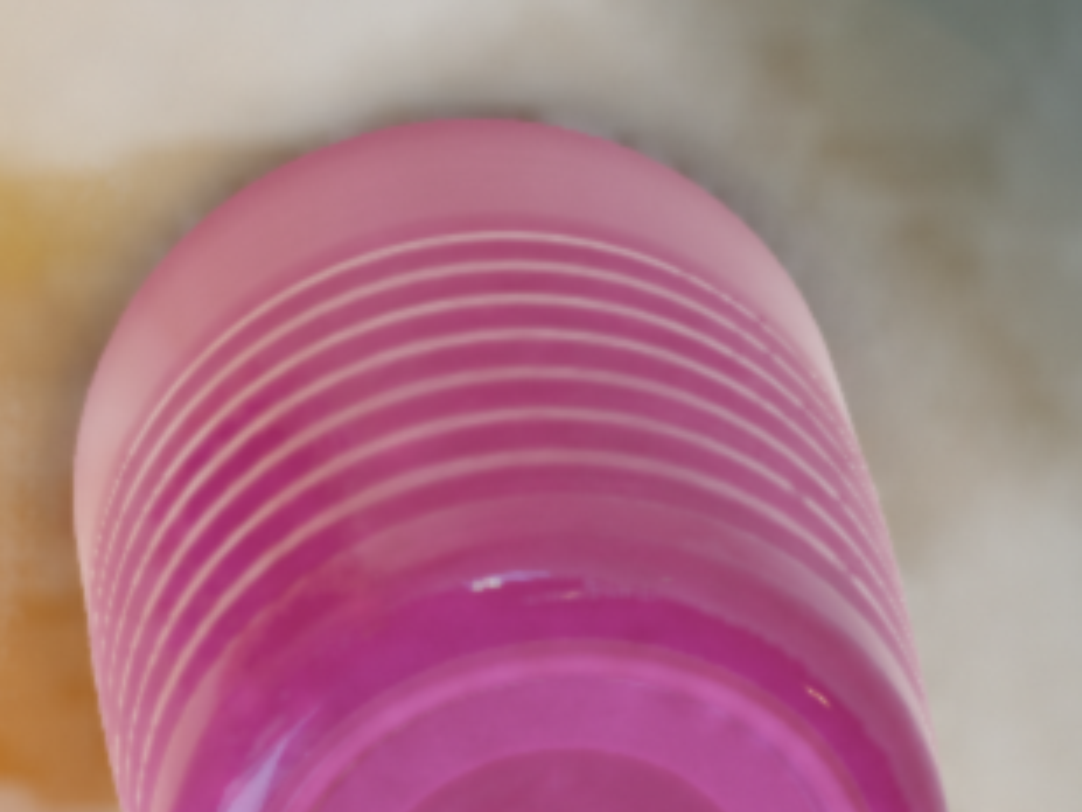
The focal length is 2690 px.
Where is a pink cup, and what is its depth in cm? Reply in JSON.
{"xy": [477, 425], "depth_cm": 19.6}
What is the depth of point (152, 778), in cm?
19.9
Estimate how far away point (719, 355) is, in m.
0.213
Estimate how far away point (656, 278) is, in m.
0.222
